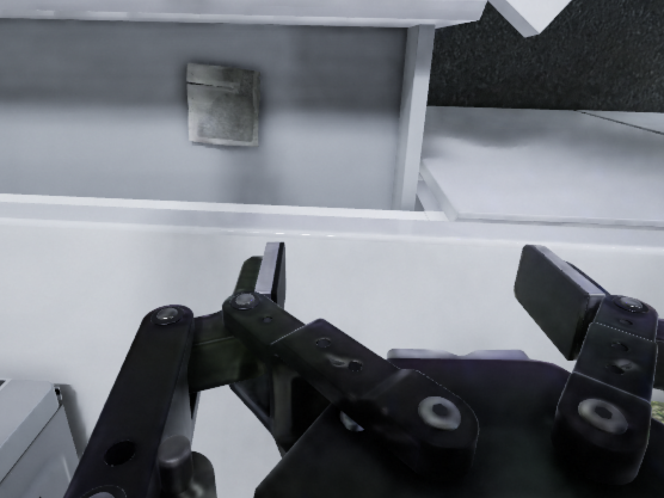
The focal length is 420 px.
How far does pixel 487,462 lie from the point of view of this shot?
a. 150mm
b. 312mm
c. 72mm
c. 72mm

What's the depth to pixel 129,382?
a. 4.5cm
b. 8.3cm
b. 8.3cm

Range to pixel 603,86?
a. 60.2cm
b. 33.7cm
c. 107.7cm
c. 107.7cm

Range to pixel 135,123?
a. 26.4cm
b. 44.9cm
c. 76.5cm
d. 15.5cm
b. 44.9cm

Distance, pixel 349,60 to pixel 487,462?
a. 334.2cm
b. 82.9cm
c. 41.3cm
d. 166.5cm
c. 41.3cm

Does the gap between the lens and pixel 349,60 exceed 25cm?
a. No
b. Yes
b. Yes

